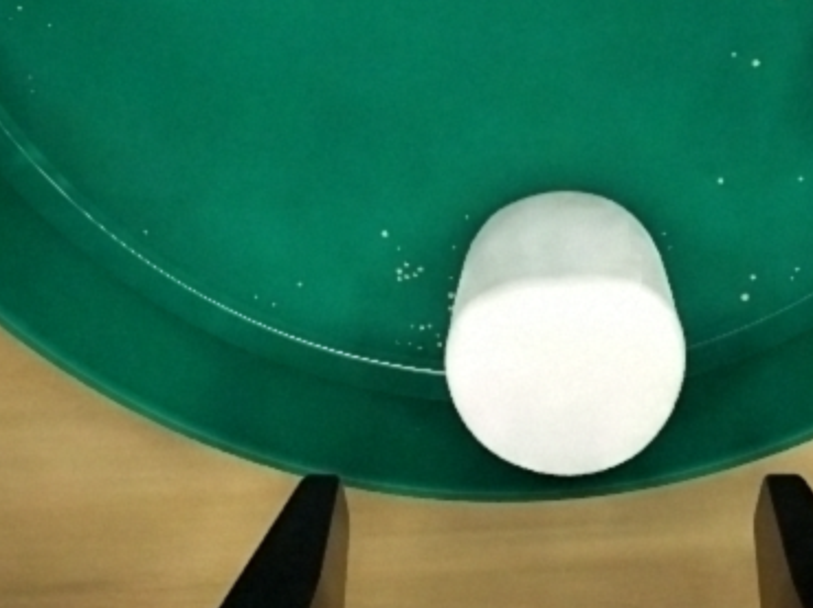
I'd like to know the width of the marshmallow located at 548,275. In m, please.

Around 0.028 m, I'd say.

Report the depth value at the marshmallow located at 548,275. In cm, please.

Roughly 13.3 cm from the viewpoint.

